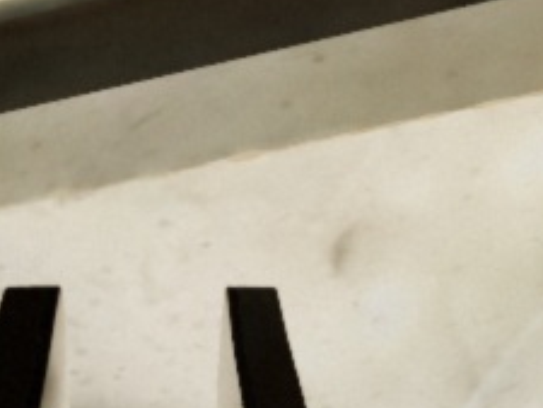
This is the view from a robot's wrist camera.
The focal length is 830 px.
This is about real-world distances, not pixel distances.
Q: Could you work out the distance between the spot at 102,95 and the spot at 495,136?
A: 8.2 centimetres
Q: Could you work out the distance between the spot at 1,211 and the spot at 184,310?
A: 4.8 centimetres
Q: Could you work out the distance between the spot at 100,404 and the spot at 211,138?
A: 7.9 centimetres
